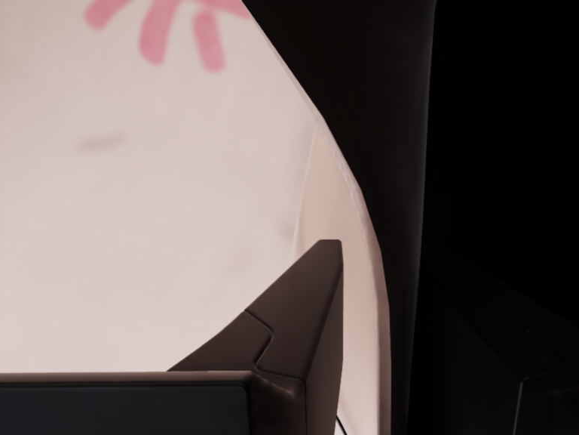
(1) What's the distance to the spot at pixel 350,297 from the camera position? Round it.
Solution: The depth is 13 centimetres.
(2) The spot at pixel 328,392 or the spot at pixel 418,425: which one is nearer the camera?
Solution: The spot at pixel 328,392 is the nearer one.
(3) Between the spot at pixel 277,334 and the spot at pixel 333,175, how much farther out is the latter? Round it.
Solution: Depth difference is 7 centimetres.
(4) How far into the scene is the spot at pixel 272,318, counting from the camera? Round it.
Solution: I'd say 8 centimetres.
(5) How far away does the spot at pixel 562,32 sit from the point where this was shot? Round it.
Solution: It's about 17 centimetres away.
